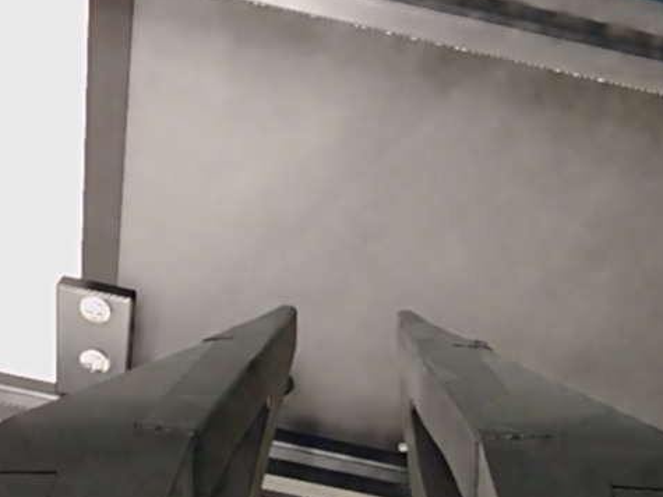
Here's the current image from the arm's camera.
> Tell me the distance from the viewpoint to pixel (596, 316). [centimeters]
Roughly 22.4 centimeters.
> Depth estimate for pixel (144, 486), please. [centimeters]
About 8.2 centimeters from the camera.
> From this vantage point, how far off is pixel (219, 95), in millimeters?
Roughly 195 millimeters.
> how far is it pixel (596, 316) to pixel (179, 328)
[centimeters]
They're about 13.0 centimeters apart.
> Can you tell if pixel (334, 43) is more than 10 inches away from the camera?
no
